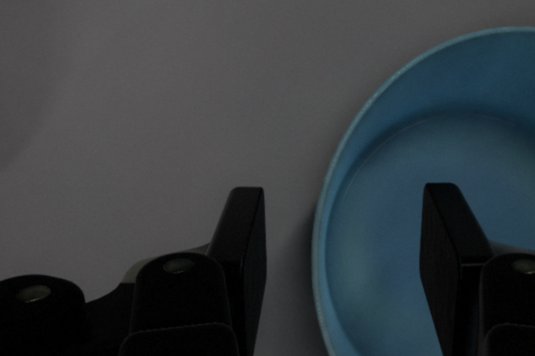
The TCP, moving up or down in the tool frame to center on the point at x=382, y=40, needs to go 2.8 centimeters up.
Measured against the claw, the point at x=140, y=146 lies left.
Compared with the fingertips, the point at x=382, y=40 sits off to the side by 1.5 centimeters right.
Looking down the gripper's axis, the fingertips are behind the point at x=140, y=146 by 5.4 centimeters.
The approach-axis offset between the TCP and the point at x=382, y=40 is 8.6 centimeters.
